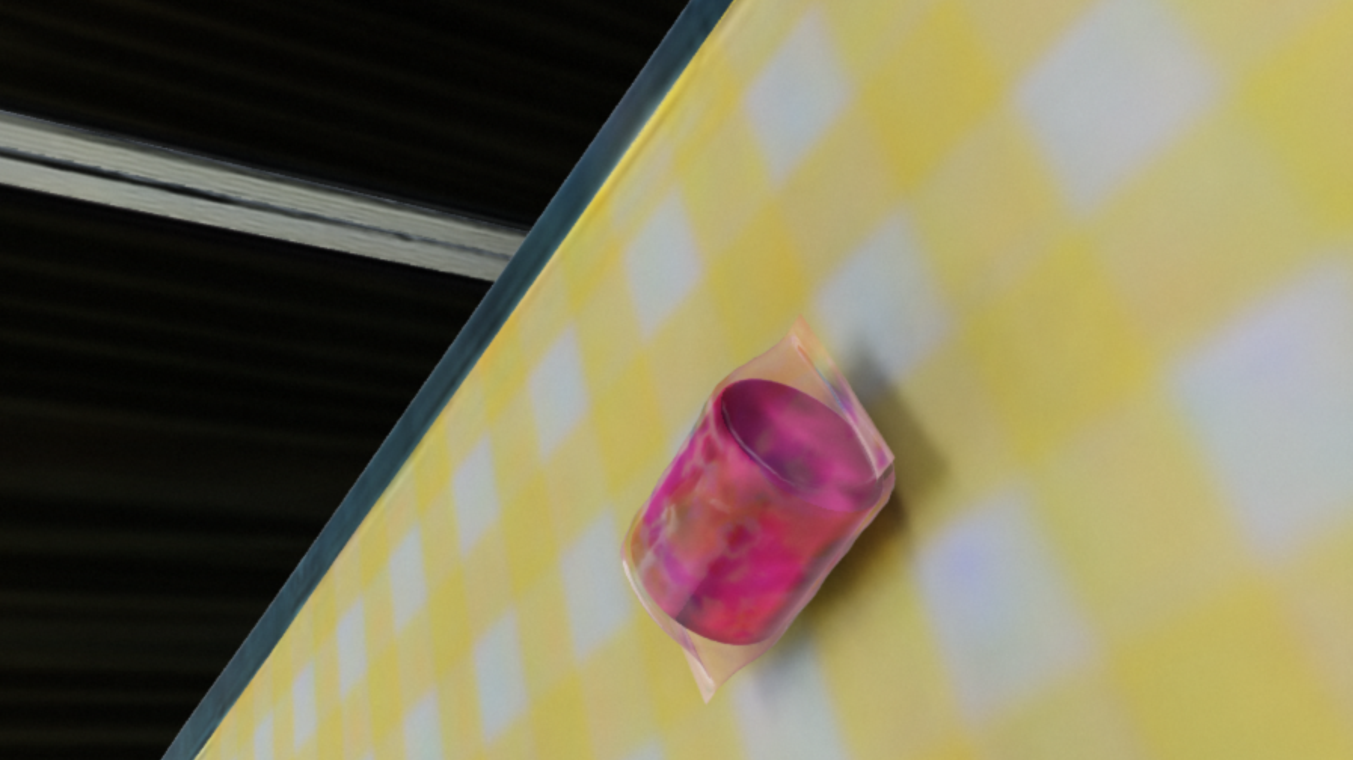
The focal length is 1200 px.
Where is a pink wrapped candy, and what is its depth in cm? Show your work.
Location: (717, 579)
Endpoints: (659, 627), (848, 383)
Span in the image = sqrt((848 - 659)**2 + (627 - 383)**2) = 309 px
Actual span ~ 5.2 cm
Depth = focal length * actual span / span in the image = 1200 * 5.2 / 309 = 20.2 cm
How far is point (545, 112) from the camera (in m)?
0.92
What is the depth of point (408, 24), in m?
0.84
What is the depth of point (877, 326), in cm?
21.1
